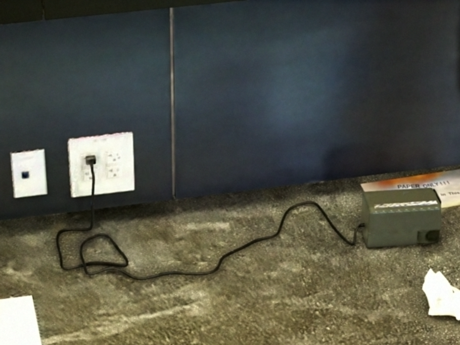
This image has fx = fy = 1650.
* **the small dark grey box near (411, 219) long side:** 0.17 m.
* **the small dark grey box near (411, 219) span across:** 0.12 m.
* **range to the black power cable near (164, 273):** 3.39 m.
